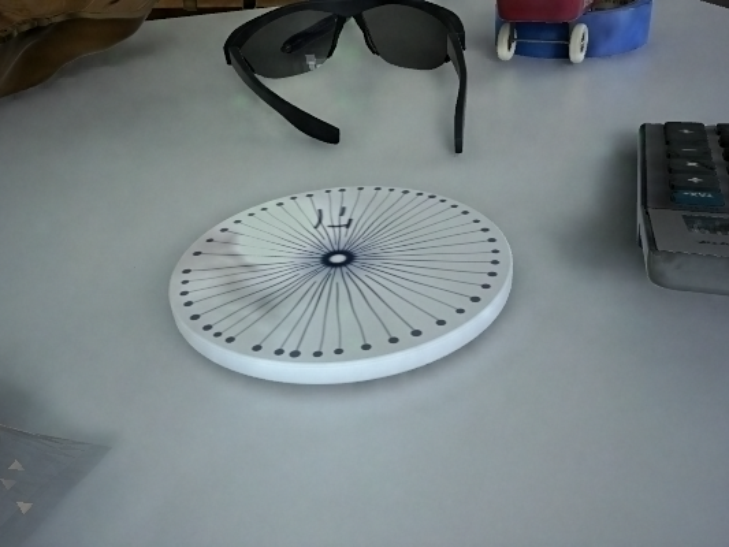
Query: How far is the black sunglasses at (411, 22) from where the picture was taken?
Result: 39.6cm
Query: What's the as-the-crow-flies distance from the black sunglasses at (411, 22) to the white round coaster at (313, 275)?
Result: 25.7cm
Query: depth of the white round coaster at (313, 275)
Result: 19.2cm
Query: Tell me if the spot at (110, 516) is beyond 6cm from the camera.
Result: yep
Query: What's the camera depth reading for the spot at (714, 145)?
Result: 23.7cm
